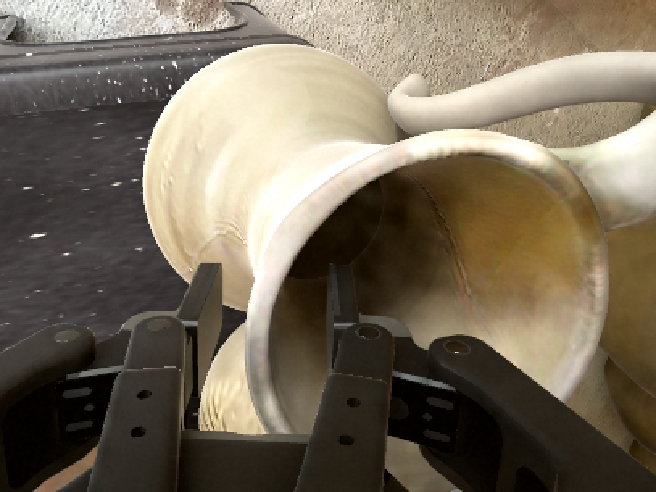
jaw alignment to the spot at pixel column 453, row 116: Right 8 cm, up 4 cm.
tip-to-spot at pixel column 232, row 171 offset: Left 3 cm, up 2 cm, forward 9 cm.
left or right from the gripper to the spot at pixel column 23, row 233: Left.
viewer distance to the spot at pixel column 23, row 233: 35 cm.
the spot at pixel column 453, row 116 z-depth: 25 cm.
